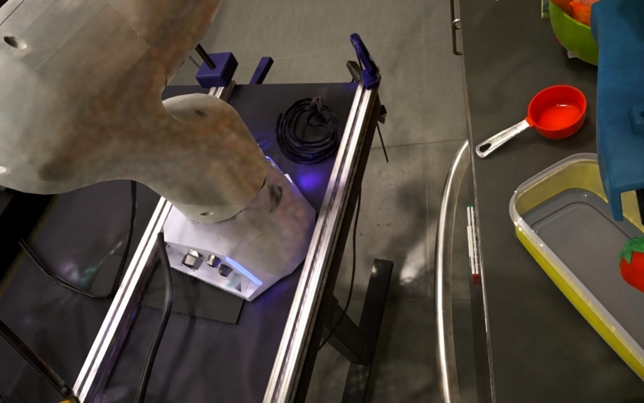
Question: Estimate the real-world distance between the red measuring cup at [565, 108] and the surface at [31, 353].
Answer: approx. 72.7 cm

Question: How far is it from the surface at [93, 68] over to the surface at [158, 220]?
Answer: approx. 40.7 cm

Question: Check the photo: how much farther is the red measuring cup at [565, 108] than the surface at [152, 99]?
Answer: approx. 23.4 cm

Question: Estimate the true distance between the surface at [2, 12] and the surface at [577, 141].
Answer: approx. 58.3 cm

